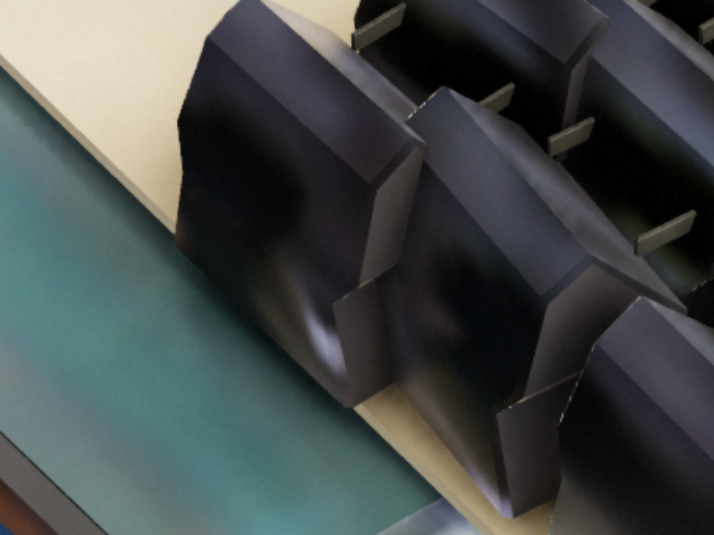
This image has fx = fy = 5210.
How far away from the viewer does the point at (479, 261) sit, in mm? Tell me briefly.
Answer:
Roughly 715 mm.
From the camera, how far is the point at (468, 270), in mm? Tell me briefly.
Answer:
Close to 717 mm.
Tell me the distance between the camera and the point at (333, 242). (Unit: mm) Tell me briefly.
Answer:
That's 728 mm.
What distance is the point at (162, 258) from the camera at, in mm? Tell me briefly.
Answer:
About 774 mm.
Tell me the distance between the camera and the point at (55, 46). (Unit: mm) Tell me briefly.
Answer:
Maybe 795 mm.
distance from the point at (491, 54) to the point at (468, 270), in mm? Tell me briefly.
Answer:
Around 40 mm.
What is the Euclidean distance between the point at (333, 242) and the point at (162, 258), in mm? Tell me briefly.
Answer:
Around 53 mm.
